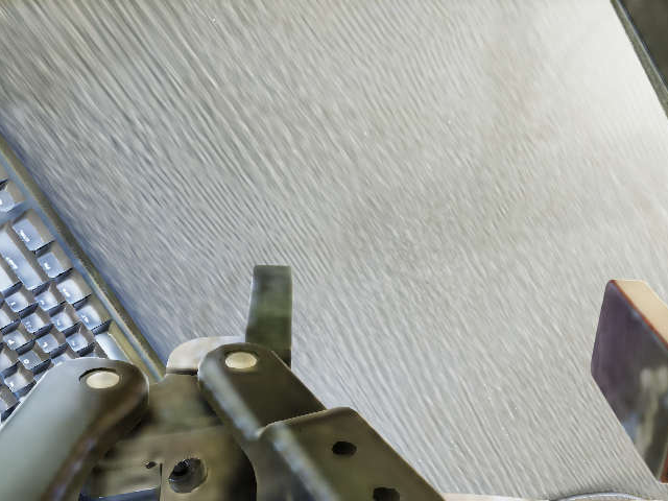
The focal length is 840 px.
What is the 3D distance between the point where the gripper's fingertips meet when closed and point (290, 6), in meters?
0.412

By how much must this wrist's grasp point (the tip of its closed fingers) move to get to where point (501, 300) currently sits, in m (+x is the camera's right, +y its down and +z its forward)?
(0.103, 0.025, 0.458)

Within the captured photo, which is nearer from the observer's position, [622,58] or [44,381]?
[44,381]

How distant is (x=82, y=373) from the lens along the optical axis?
0.113 m

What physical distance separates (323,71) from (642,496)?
0.438m

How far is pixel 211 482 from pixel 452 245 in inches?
19.96

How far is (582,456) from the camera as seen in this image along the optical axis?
0.688 metres

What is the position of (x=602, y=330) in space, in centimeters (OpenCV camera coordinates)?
(5.2, 1.6, 16.6)

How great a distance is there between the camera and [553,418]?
26.49 inches

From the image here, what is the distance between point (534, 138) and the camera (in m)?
0.578

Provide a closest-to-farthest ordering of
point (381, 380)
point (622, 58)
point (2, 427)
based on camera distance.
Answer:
point (2, 427) < point (622, 58) < point (381, 380)

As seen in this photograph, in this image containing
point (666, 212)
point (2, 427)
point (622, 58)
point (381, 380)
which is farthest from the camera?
point (381, 380)

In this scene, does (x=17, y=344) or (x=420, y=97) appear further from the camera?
(x=17, y=344)

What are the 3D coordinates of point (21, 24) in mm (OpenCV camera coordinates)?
(-206, -149, 554)

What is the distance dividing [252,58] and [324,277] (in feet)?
0.551

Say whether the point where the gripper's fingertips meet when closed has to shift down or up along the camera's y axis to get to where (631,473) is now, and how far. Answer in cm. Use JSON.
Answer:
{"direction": "down", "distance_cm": 17.0}

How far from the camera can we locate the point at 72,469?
0.095 metres

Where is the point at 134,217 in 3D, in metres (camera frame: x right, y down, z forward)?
(-0.145, -0.024, 0.610)

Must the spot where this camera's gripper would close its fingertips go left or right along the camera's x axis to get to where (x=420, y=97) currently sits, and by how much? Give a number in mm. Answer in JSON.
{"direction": "right", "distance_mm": 36}

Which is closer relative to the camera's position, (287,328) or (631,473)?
(287,328)

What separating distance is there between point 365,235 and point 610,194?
0.566ft

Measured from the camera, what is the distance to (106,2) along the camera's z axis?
21.51 inches

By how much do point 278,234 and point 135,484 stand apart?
50.1 centimetres

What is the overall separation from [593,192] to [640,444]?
47.1 cm

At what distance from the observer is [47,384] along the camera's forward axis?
110 mm

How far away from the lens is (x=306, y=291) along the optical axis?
0.631m

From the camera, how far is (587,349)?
2.119 ft
